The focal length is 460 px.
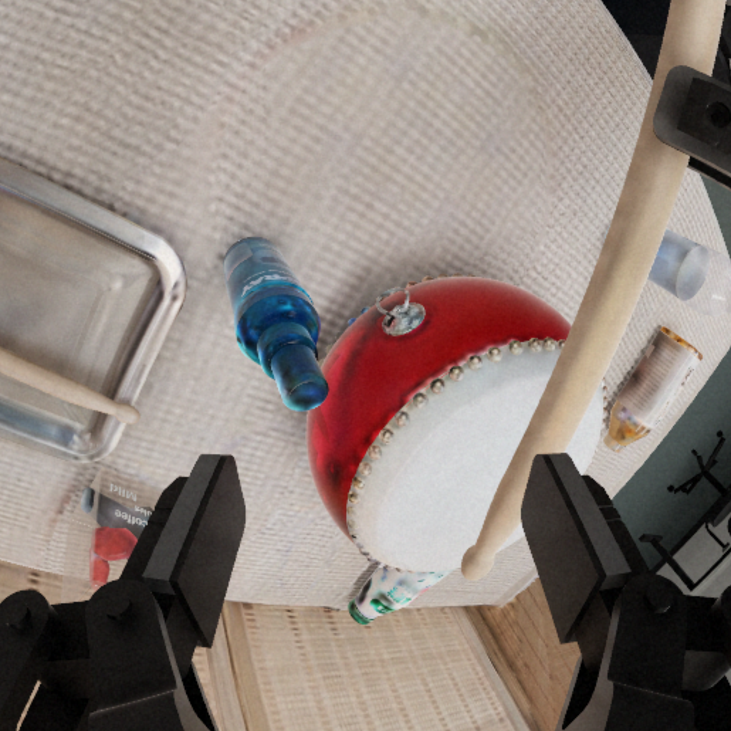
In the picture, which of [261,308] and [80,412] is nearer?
[261,308]

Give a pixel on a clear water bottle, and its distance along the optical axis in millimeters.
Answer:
(711, 268), 283 millimeters

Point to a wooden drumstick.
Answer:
(629, 226)

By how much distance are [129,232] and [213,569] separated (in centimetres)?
22.3

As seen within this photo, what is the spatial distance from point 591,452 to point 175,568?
1.115 ft

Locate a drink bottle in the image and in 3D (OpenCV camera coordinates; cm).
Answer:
[655,386], at (35.4, 2.1, 47.9)

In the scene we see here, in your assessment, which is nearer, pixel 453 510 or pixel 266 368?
pixel 266 368

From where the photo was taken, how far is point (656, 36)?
1.183ft

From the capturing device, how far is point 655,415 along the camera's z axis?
484 mm

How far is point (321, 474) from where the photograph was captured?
0.294 m

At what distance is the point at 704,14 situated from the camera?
0.230ft

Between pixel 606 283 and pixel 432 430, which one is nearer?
pixel 606 283

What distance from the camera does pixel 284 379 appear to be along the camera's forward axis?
172 mm

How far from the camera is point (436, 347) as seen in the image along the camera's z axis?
0.256 meters

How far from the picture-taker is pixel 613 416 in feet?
1.719

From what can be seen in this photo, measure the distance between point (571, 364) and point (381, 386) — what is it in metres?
0.145

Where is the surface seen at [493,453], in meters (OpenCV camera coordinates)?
(0.081, 0.055, 0.278)

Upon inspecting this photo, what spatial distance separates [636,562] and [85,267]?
0.308 meters

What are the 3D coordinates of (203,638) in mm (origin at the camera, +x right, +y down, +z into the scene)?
(-30, 50, 70)

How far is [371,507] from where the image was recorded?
267 mm
